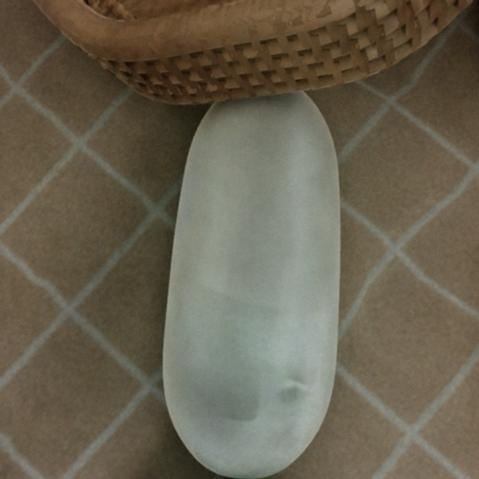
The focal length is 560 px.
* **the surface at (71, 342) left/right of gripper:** Left
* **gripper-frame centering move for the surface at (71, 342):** Left: 70 mm / down: 50 mm
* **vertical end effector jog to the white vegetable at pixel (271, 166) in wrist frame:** Up: 18 mm
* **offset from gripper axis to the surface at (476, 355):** Right: 73 mm / down: 53 mm
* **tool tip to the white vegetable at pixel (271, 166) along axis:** 94 mm
